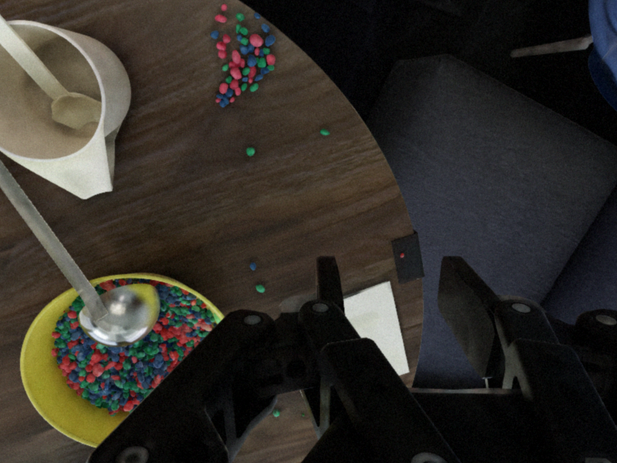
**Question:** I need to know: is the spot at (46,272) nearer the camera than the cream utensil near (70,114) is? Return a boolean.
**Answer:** False

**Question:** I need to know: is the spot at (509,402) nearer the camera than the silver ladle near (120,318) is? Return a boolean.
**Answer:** True

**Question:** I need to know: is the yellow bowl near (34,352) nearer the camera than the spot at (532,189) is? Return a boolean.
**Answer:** True

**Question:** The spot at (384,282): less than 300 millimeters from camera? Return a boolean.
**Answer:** False

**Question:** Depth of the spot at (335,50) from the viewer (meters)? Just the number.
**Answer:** 1.374

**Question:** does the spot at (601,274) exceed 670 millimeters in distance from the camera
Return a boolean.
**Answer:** True

